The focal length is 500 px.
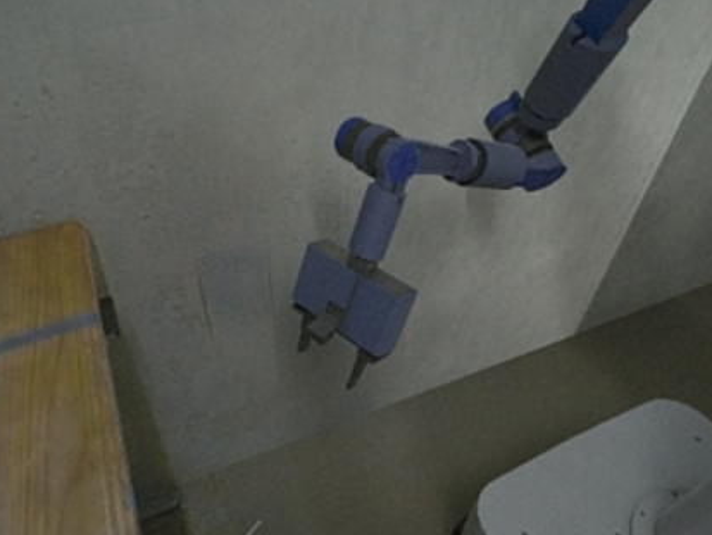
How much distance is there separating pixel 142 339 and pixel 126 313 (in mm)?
77

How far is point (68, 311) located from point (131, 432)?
1.972 ft

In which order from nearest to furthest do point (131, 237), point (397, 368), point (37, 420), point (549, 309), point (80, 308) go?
point (37, 420)
point (80, 308)
point (131, 237)
point (397, 368)
point (549, 309)

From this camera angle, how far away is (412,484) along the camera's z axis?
1.353 m

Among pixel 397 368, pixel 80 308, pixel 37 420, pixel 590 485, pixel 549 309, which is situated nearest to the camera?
pixel 37 420

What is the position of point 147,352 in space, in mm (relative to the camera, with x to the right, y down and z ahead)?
(-417, 170, 950)

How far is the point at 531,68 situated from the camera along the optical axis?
0.970 meters

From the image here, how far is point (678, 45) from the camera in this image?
44.05 inches

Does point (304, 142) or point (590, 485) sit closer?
point (304, 142)

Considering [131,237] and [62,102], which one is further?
[131,237]

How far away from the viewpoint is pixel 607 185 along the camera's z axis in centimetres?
131.8

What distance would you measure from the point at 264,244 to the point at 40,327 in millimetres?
433

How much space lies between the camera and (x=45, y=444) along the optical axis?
458 millimetres

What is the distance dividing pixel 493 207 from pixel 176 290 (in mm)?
709

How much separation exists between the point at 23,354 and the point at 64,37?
0.387 metres

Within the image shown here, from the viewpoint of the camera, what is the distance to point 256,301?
3.291ft

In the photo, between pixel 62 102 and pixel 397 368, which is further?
pixel 397 368

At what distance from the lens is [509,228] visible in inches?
49.00

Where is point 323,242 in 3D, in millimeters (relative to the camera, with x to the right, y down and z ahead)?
(-47, -33, 668)

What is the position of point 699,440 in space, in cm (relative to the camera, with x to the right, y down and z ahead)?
(70.3, 36.4, 116.6)

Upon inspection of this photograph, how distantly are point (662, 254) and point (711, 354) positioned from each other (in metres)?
0.365

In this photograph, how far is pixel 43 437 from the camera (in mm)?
463

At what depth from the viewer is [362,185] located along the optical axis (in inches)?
37.39
